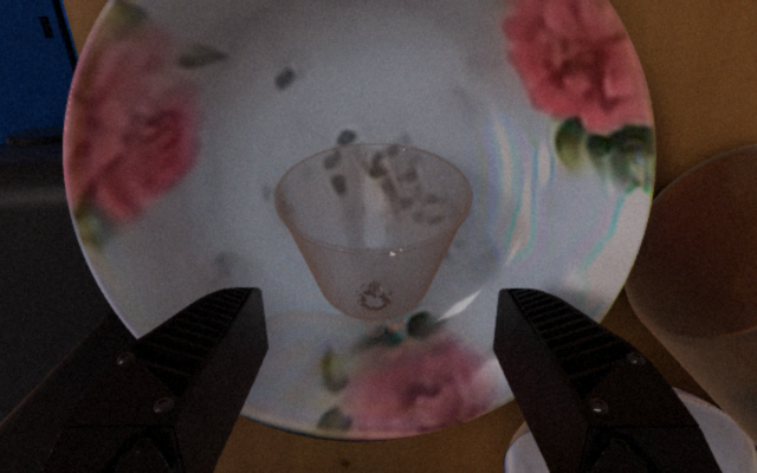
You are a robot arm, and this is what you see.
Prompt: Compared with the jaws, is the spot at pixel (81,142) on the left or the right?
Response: Hmm, left.

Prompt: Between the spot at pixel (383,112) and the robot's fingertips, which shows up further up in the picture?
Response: In the picture, the spot at pixel (383,112) appears further up.

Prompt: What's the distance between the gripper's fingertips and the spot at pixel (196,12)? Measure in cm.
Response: Roughly 10.9 cm.

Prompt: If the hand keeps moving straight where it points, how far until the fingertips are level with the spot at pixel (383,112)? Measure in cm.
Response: 4.2 cm more.

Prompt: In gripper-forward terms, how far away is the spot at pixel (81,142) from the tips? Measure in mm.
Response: It's 8 mm.

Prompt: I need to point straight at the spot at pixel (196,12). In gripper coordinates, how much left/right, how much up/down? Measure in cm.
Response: Move the gripper 5.8 cm left and 9.1 cm up.

